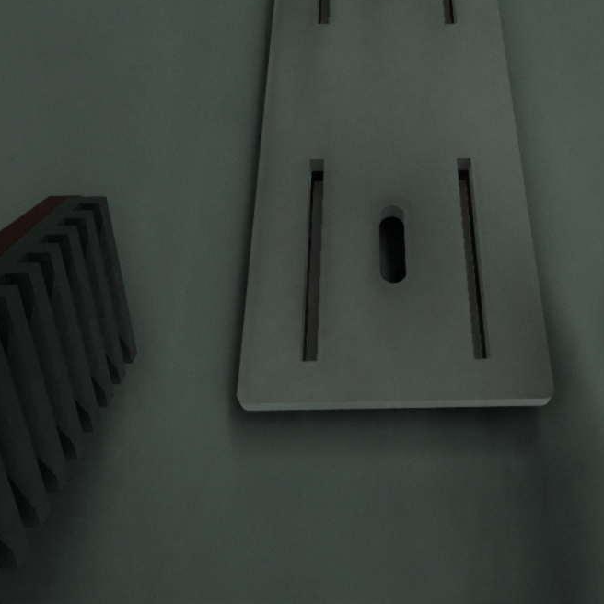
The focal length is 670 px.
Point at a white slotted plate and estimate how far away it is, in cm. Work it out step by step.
Position in the image: (375, 76)
Edge pixels: (259, 154), (519, 150)
Size in the image = √((519 - 259)² + (154 - 150)²) = 260 px
Physical size ≈ 4.1 cm
Depth = focal length · physical size / size in the image = 670 · 4.1 / 260 = 10.6 cm
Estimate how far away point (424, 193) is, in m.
0.101
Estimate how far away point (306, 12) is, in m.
0.121
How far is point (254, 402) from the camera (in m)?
0.085
